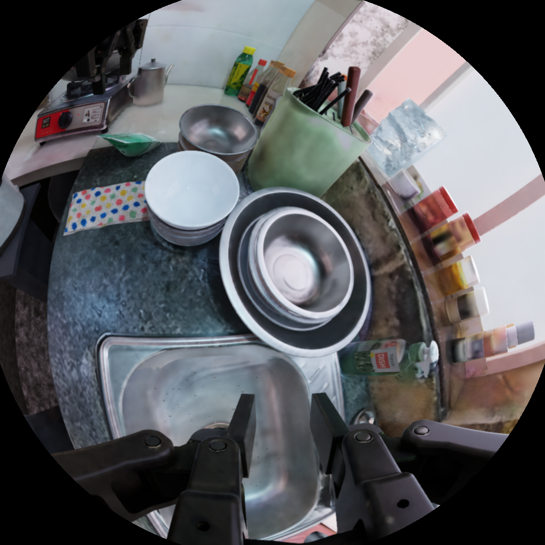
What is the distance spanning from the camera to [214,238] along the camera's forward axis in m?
0.345

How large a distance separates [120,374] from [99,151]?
506mm

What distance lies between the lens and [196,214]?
0.963ft

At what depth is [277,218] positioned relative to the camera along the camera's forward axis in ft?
0.925

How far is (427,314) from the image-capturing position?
0.269 m

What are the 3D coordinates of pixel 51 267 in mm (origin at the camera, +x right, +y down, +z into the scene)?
(-386, -8, 188)

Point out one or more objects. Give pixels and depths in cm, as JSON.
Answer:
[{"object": "nested steel bowls", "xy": [286, 248], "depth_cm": 35.1}, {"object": "green dish soap bottle", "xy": [357, 363], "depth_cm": 30.5}, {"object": "crumpled pale-blue bag", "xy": [389, 143], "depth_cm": 34.2}, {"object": "seasoning jar", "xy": [462, 275], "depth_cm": 26.6}]

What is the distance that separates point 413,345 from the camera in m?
0.231

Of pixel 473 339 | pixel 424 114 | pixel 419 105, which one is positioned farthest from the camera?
pixel 419 105

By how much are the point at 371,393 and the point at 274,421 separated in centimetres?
23.7

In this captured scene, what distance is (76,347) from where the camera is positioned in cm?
17.9

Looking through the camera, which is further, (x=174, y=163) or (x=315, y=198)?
(x=315, y=198)

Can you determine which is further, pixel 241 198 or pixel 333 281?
pixel 241 198

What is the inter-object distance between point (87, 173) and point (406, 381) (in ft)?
2.638

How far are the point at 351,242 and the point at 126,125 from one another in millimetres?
694

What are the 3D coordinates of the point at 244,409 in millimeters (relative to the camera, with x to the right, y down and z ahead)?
(-11, 55, 66)

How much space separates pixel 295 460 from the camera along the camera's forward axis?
1.020 ft

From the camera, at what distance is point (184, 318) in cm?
27.6
